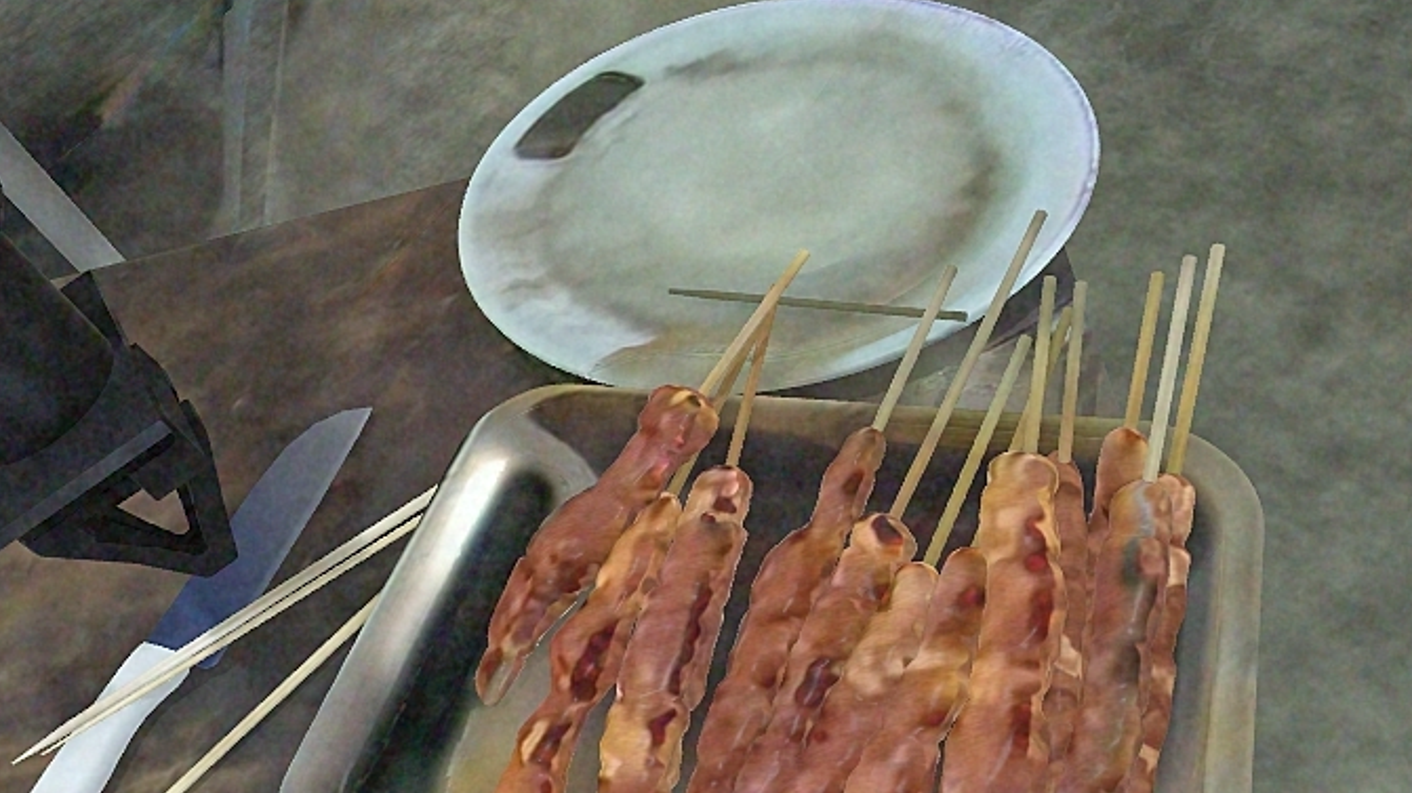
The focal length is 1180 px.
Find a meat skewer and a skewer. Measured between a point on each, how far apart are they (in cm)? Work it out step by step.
Meat skewer: pixel (630, 486), depth ~ 42.9 cm
Skewer: pixel (264, 707), depth ~ 47.0 cm
Gap in the image plane ~ 17.1 cm
Depth gap = 47.0 - 42.9 = 4.1 cm
Total distance = sqrt(gap in the image plane**2 + depth gap**2) = sqrt(17.1**2 + 4.1**2) = 17.6 cm
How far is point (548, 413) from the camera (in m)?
0.484
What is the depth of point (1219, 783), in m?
0.317
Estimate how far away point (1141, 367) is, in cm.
39.3
